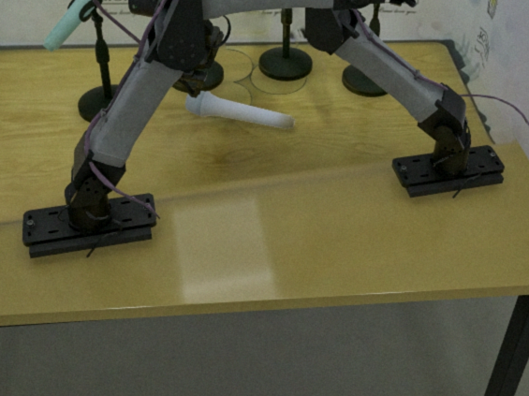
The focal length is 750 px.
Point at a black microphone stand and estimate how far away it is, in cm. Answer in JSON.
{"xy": [101, 94], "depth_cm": 145.6}
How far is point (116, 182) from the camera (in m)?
1.115
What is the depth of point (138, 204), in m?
1.216
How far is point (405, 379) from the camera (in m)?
1.884
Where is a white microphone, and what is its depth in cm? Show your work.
Position in the image: (213, 107)
Edges: (185, 101), (292, 116)
Size in pixels = √((292 - 185)² + (116 - 101)²) = 108 px
True size ≈ 20.6 cm
Depth = focal length × true size / size in pixels = 750 × 20.6 / 108 = 143.1 cm
